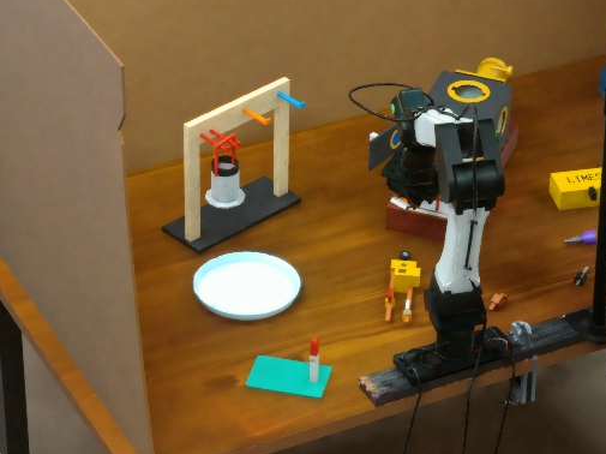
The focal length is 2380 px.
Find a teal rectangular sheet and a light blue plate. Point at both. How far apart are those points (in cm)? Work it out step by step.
Teal rectangular sheet: pixel (282, 371), depth ≈ 394.4 cm
Light blue plate: pixel (223, 292), depth ≈ 412.1 cm
Gap in the image plane ≈ 16.9 cm
Depth gap = 412.1 − 394.4 = 17.7 cm
Total distance = √(gap in the image plane² + depth gap²) = √(16.9² + 17.7²) = 24.5 cm
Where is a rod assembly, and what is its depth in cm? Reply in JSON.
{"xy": [402, 281], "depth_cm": 413.1}
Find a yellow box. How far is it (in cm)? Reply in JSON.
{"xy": [583, 181], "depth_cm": 438.0}
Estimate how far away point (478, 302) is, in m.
3.886
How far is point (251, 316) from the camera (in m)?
4.042
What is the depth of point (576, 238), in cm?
428.0
